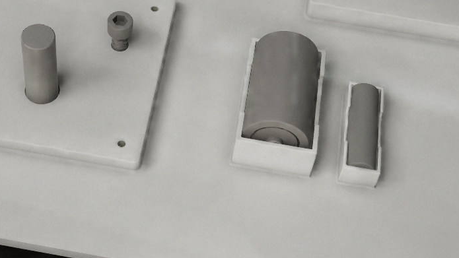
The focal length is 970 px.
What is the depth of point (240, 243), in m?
0.45
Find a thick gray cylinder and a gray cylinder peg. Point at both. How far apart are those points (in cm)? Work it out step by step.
Thick gray cylinder: pixel (277, 71), depth: about 46.9 cm
Gray cylinder peg: pixel (33, 37), depth: about 45.0 cm
Offset across the image: about 11.6 cm
Depth offset = 46.9 - 45.0 = 1.9 cm
Total distance = sqrt(offset across the image^2 + depth offset^2) = sqrt(11.6^2 + 1.9^2) = 11.8 cm
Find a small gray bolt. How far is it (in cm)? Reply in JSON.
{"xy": [123, 24], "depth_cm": 49.4}
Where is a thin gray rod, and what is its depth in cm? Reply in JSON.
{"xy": [360, 92], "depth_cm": 48.7}
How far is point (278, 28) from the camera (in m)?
0.53
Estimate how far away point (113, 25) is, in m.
0.49
